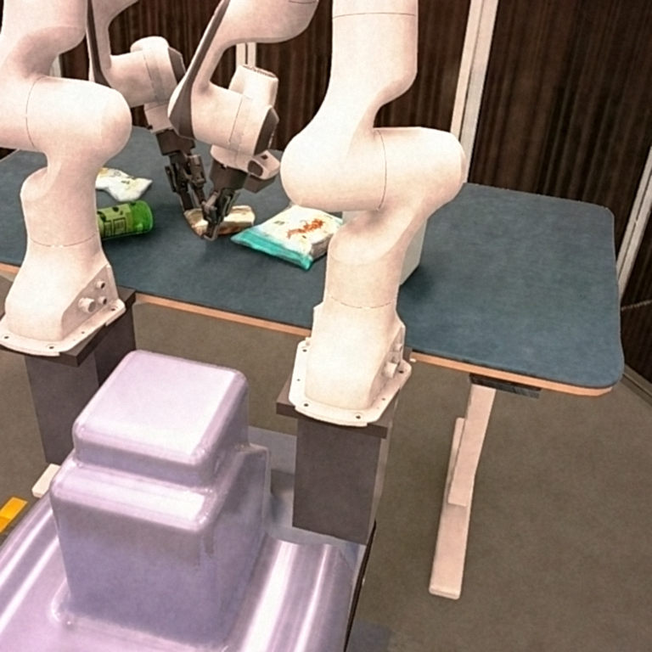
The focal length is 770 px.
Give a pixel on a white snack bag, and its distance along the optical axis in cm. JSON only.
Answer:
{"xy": [114, 181], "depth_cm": 172.8}

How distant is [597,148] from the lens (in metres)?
2.138

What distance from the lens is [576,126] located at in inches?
83.07

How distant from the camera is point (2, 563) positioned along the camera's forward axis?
4.306ft

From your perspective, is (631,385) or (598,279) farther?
(631,385)

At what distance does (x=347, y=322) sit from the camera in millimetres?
1142

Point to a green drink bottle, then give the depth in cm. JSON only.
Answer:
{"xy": [129, 218], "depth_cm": 153.4}

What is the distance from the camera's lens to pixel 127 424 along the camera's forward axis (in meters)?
1.084

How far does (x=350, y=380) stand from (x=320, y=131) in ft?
1.163

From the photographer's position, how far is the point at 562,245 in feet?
5.416

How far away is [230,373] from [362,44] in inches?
20.29

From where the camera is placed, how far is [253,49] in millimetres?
2262

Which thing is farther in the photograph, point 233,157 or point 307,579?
point 233,157

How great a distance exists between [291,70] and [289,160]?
1.359 meters

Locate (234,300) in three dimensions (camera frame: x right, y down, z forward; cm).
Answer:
(-16.6, -4.7, 140.6)

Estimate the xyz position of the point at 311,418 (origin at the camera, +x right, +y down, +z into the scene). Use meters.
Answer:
(-0.021, 0.138, 1.154)

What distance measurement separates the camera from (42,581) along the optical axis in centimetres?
131.2

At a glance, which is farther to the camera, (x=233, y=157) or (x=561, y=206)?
(x=561, y=206)

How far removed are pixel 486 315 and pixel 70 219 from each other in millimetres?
738
